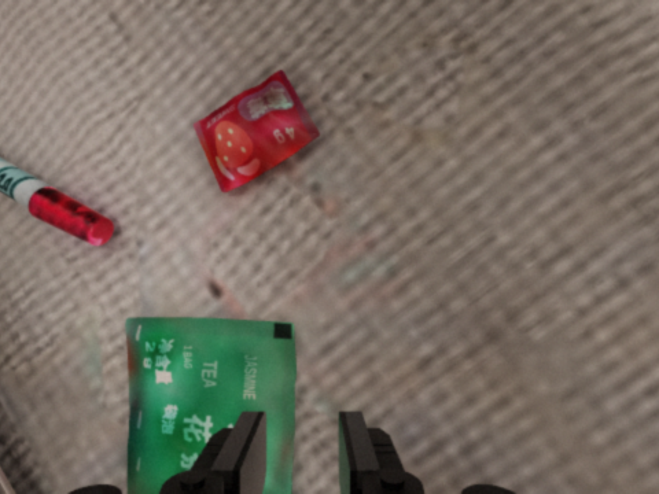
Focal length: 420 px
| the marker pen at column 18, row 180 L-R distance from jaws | Left 15.6 cm |
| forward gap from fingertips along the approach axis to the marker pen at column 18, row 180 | 10.3 cm |
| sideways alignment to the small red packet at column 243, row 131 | Left 3.2 cm |
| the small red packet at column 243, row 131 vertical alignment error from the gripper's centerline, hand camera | Up 11.6 cm |
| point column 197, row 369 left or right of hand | Left |
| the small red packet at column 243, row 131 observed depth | 20.4 cm |
